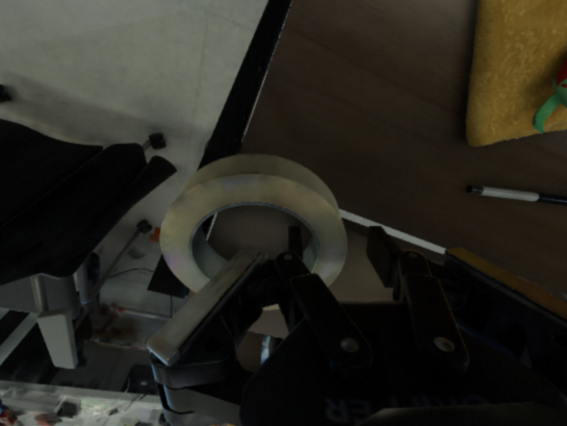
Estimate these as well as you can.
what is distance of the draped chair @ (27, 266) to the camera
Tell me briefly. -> 52.0 centimeters from the camera.
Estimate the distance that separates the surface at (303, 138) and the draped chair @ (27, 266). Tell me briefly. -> About 61.1 centimeters apart.
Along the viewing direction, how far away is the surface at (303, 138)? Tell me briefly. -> About 27.3 centimeters from the camera.
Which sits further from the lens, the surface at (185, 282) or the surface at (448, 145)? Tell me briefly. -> Probably the surface at (448, 145).
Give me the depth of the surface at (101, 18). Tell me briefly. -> Roughly 78.3 centimeters from the viewpoint.
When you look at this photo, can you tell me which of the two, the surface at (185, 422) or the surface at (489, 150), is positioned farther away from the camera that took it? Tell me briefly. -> The more distant is the surface at (489, 150).
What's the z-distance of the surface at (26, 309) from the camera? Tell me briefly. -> 82.0 centimeters.
